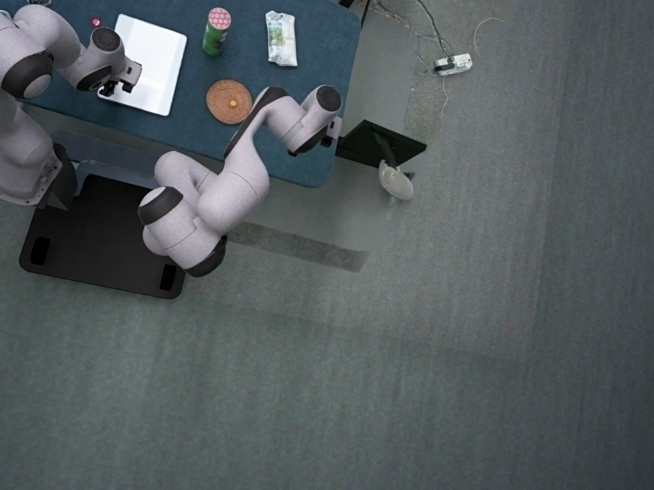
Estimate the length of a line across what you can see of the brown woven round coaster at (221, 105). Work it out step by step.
Physical size ≈ 15.3 cm
Opposite edges: (214, 116), (243, 86)
Size in pixels = √((243 − 214)² + (116 − 86)²) = 42 px
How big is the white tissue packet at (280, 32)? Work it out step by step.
Physical size ≈ 18.8 cm
Opposite edges: (279, 13), (283, 65)
Size in pixels = √((283 − 279)² + (65 − 13)²) = 52 px
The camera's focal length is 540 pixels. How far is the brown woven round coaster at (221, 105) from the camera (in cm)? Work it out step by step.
Depth = focal length × physical size ÷ size in pixels = 540 × 15.3 ÷ 42 = 196.7 cm
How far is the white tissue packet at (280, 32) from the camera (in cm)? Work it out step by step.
Depth = focal length × physical size ÷ size in pixels = 540 × 18.8 ÷ 52 = 195.2 cm
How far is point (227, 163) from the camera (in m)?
1.195
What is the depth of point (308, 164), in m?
1.955
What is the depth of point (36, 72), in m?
1.048
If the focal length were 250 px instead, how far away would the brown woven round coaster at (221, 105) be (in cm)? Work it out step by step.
Depth = focal length × physical size ÷ size in pixels = 250 × 15.3 ÷ 42 = 91.1 cm
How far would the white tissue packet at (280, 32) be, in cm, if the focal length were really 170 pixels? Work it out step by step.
Depth = focal length × physical size ÷ size in pixels = 170 × 18.8 ÷ 52 = 61.5 cm
